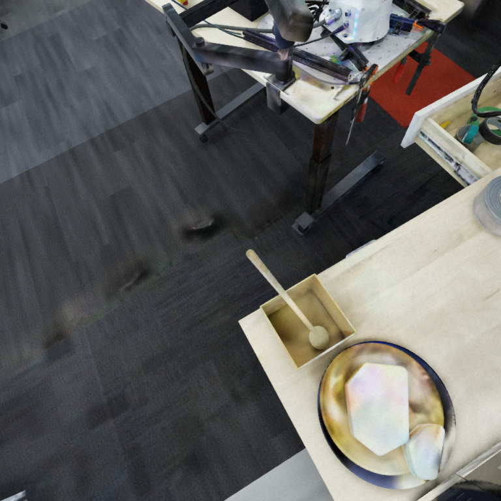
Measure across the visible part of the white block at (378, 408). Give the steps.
Physical span: about 10.5 cm
Edges: (347, 409), (408, 408)
Span in the image = sqrt((408 - 347)^2 + (409 - 408)^2) = 61 px
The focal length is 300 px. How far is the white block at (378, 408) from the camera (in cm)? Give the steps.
Distance from the camera = focal length * physical span / span in the image = 300 * 10.5 / 61 = 51.6 cm
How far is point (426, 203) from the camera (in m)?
1.702
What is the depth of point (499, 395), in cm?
58.1
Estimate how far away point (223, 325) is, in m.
1.574
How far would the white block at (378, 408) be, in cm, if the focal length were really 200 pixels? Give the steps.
Distance from the camera = focal length * physical span / span in the image = 200 * 10.5 / 61 = 34.4 cm
